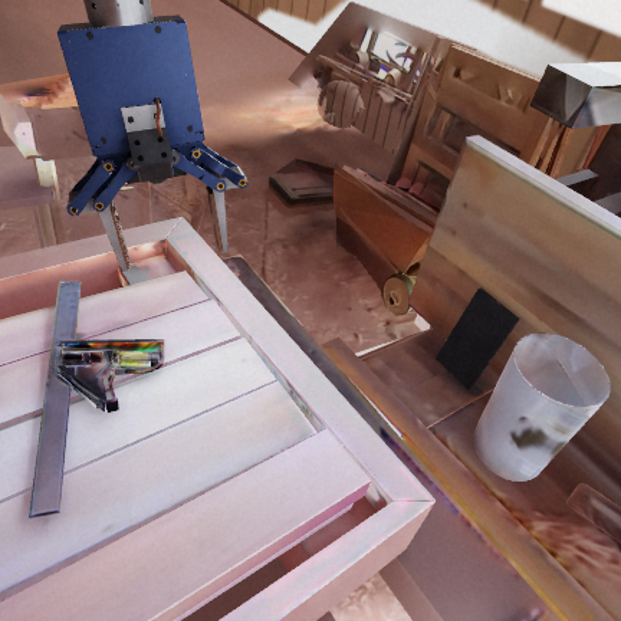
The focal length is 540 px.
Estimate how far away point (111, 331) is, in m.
0.615
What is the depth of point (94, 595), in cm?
38.7
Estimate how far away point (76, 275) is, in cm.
71.5
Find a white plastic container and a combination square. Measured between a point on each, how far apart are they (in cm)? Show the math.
White plastic container: pixel (538, 406), depth ≈ 67.9 cm
Combination square: pixel (98, 354), depth ≈ 56.4 cm
Gap across the image ≈ 51.5 cm
Depth gap = 67.9 - 56.4 = 11.5 cm
Straight-line distance = √(gap across the image² + depth gap²) = √(51.5² + 11.5²) = 52.8 cm
